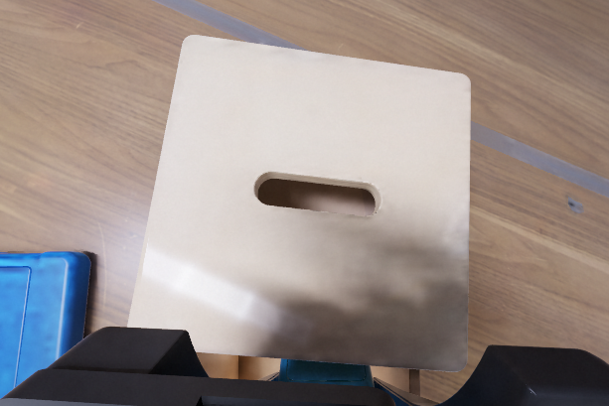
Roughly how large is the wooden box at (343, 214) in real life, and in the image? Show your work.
Real span ≈ 14.8 cm
Edge pixels: (154, 187), (468, 233)
Span in the image = sqrt((468 - 154)^2 + (233 - 187)^2) = 317 px
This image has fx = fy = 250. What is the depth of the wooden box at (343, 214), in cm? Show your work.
Depth = focal length * real span / span in the image = 250 * 14.8 / 317 = 11.7 cm
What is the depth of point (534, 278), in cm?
23.6
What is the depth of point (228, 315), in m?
0.107
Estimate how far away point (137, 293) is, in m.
0.105
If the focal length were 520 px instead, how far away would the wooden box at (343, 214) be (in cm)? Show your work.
Depth = focal length * real span / span in the image = 520 * 14.8 / 317 = 24.3 cm
